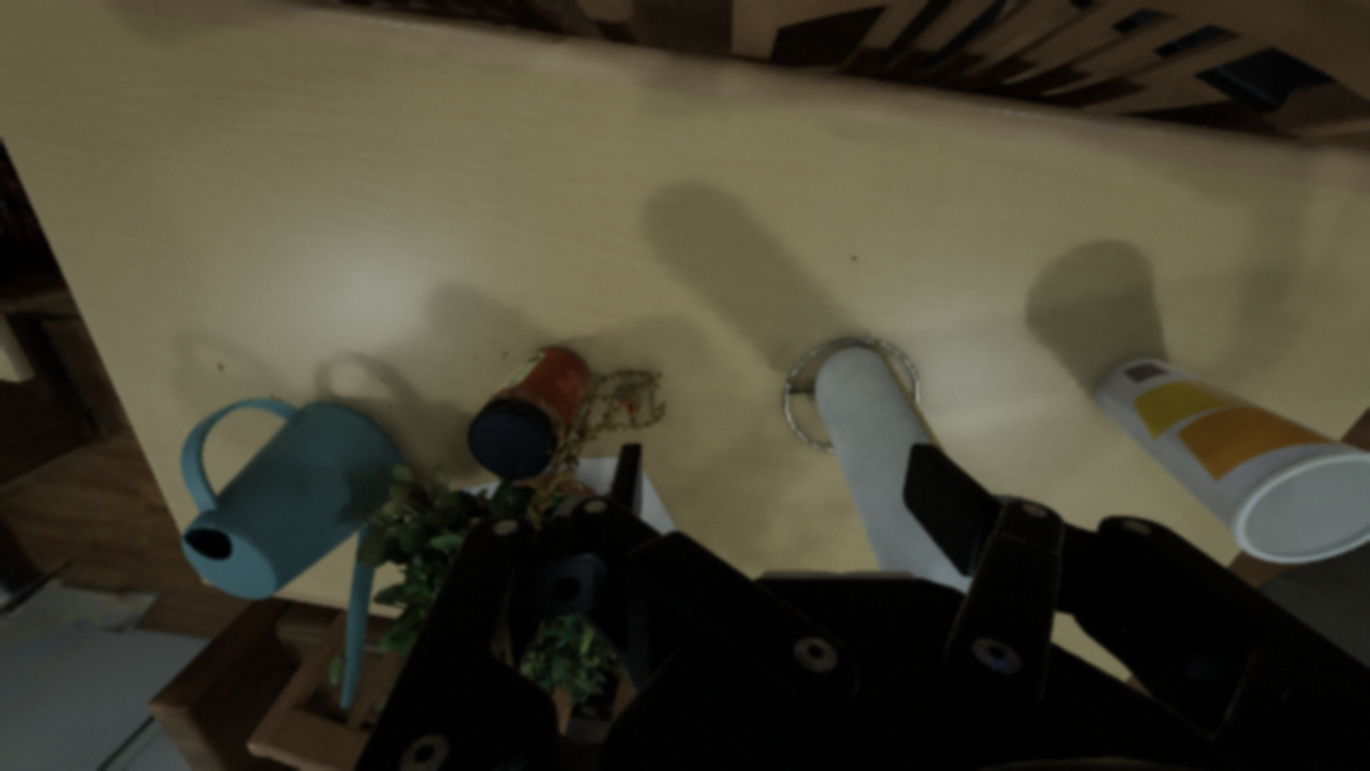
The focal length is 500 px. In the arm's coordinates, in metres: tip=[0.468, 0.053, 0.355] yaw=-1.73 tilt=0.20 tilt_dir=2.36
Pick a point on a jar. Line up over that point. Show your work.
Jar: pixel (572, 378)
Going straight down, the gripper lands at: (750, 251)
Offset right in the picture ≈ -0.162 m
Offset up in the picture ≈ -0.118 m
Picture right, in the arm's axes = (cos(yaw), sin(yaw)) = (cos(-1.73), sin(-1.73)) = (-0.159, -0.987)
Picture up, in the arm's axes = (-sin(yaw), cos(yaw)) = (0.987, -0.159)
Move = offset right · picture right + offset up · picture up = -0.162 · (-0.159, -0.987) + (-0.118) · (0.987, -0.159) = (-0.091, 0.179) m
New position = tip + move = (0.468, 0.053) + (-0.091, 0.179) = (0.377, 0.232) m
Length of the move = √((-0.091)² + 0.179²) = 0.201 m
Lined up to begin with (within 0.02 m)? 0.201 ≥ 0.02, so no
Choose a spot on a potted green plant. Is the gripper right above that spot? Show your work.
Potted green plant: pixel (452, 515)
Going straight down, the gripper lands at: (750, 251)
Offset right in the picture ≈ -0.245 m
Offset up in the picture ≈ -0.204 m
Picture right, in the arm's axes = (cos(yaw), sin(yaw)) = (cos(-1.73), sin(-1.73)) = (-0.159, -0.987)
Picture up, in the arm's axes = (-sin(yaw), cos(yaw)) = (0.987, -0.159)
Move = offset right · picture right + offset up · picture up = -0.245 · (-0.159, -0.987) + (-0.204) · (0.987, -0.159) = (-0.162, 0.274) m
New position = tip + move = (0.468, 0.053) + (-0.162, 0.274) = (0.306, 0.327) m
Length of the move = √((-0.162)² + 0.274²) = 0.318 m
Lined up (within 0.02 m)? 0.318 ≥ 0.02, so no
